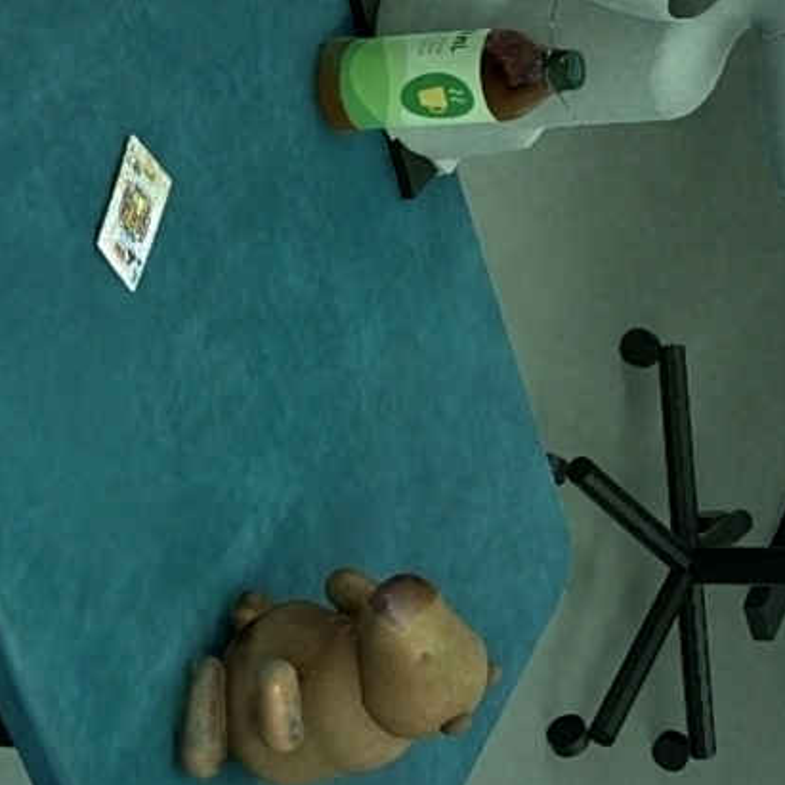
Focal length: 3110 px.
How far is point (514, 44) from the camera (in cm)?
214.4
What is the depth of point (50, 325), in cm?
190.4
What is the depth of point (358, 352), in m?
2.251
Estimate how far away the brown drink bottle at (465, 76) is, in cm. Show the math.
Actual span ≈ 17.3 cm
Edges: (315, 87), (550, 71)
Span in the image = √((550 - 315)² + (87 - 71)²) = 236 px
Depth = focal length · actual span / span in the image = 3110 · 17.3 / 236 = 228.0 cm
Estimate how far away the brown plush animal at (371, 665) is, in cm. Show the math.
Actual span ≈ 19.8 cm
Edges: (183, 710), (481, 639)
Span in the image = √((481 - 183)² + (710 - 639)²) = 306 px
Depth = focal length · actual span / span in the image = 3110 · 19.8 / 306 = 201.2 cm
